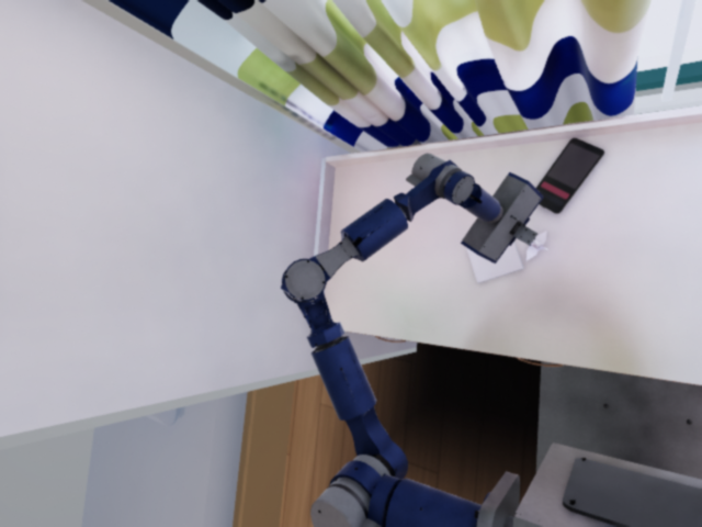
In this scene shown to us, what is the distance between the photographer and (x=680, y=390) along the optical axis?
1041mm

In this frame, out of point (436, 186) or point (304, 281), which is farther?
point (436, 186)

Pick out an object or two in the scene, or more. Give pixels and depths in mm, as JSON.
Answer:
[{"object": "black phone", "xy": [576, 168], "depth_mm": 856}]

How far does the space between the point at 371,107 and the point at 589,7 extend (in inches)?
19.51

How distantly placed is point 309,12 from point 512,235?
0.547m

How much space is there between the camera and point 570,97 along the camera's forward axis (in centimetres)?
113.5

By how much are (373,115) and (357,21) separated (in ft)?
1.168

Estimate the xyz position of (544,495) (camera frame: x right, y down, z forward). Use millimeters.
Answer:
(209, 251, 438)

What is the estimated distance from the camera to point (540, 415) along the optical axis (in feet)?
3.982

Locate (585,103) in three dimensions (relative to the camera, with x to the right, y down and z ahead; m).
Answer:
(0.677, -0.461, 1.171)

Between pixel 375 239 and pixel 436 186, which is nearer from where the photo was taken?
pixel 375 239

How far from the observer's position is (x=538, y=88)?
933 millimetres

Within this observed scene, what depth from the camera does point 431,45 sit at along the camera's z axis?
80.4cm

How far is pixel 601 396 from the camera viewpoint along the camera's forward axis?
1.133 meters

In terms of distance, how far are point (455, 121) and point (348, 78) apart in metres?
0.383

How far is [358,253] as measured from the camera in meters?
0.609

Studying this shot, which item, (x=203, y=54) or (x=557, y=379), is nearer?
(x=203, y=54)

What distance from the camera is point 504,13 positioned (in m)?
0.674
